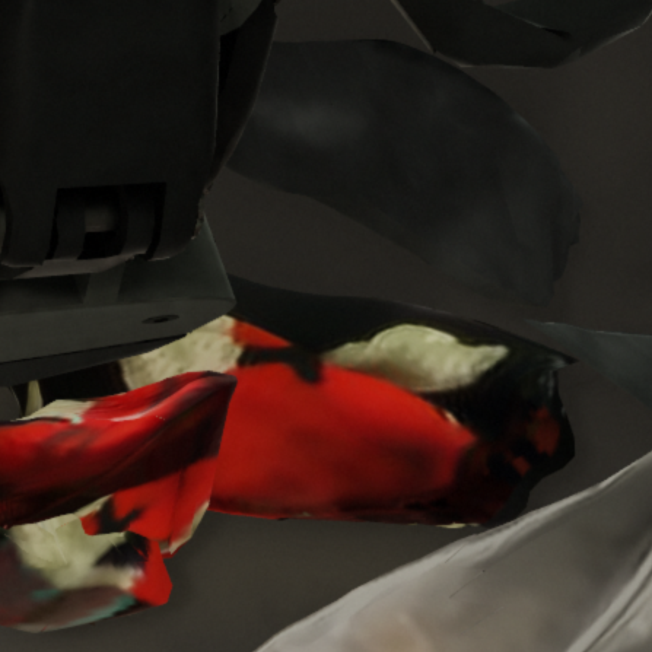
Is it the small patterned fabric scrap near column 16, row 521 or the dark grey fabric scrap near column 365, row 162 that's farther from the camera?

The dark grey fabric scrap

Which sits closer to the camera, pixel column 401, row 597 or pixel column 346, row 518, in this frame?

Pixel column 401, row 597

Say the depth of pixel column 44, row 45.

10.3 inches

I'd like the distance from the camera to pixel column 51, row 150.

10.4 inches

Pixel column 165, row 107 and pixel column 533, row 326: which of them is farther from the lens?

Pixel column 533, row 326

